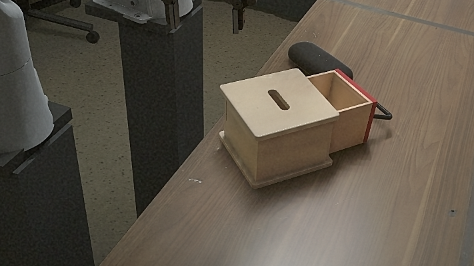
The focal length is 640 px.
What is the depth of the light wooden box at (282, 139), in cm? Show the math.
Real span ≈ 18.3 cm
Edge pixels: (267, 74), (291, 178)
Span in pixels = sqrt((291 - 267)^2 + (178 - 74)^2) = 107 px
Depth = focal length * real span / span in pixels = 640 * 18.3 / 107 = 109.5 cm
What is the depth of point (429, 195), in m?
1.06
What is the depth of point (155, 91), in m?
1.53
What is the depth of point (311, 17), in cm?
152.4
